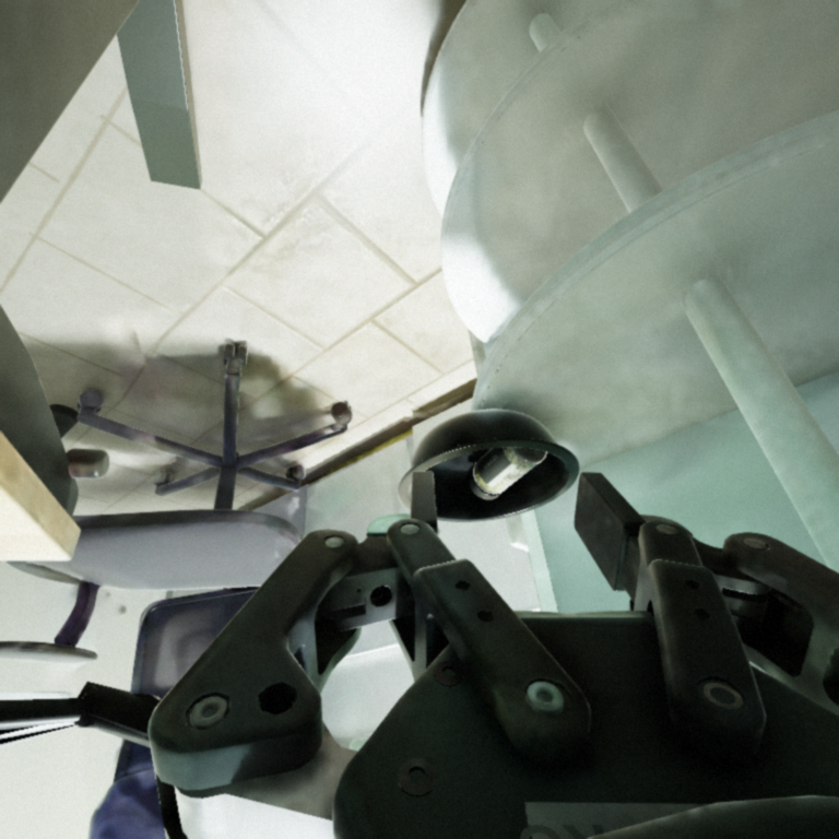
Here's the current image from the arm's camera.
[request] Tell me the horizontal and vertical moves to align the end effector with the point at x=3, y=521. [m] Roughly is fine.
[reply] Left 0.31 metres; down 0.09 metres.
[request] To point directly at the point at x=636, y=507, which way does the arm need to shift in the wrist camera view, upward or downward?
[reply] Down.
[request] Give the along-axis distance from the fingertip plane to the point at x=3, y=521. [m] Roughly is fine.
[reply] 0.14 metres.
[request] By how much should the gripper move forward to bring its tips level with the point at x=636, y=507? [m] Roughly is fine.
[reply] 0.33 metres.
